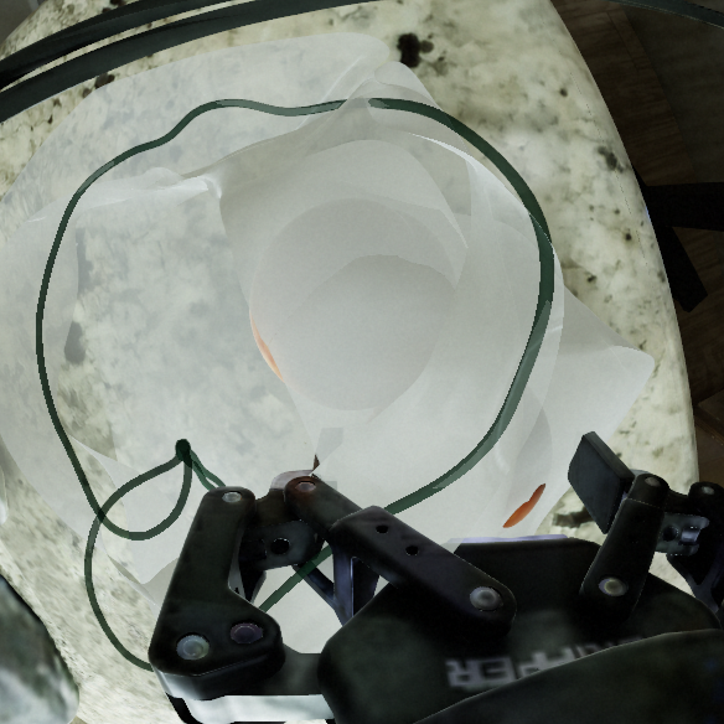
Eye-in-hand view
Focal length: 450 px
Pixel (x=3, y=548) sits 0.248 m from the camera.
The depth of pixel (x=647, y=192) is 0.797 m.
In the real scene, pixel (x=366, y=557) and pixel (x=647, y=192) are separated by 1.028 m, point to point.
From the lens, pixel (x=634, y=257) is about 0.167 m away.
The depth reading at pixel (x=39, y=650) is 0.255 m.
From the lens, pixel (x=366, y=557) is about 0.083 m away.
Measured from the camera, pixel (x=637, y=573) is 0.069 m away.
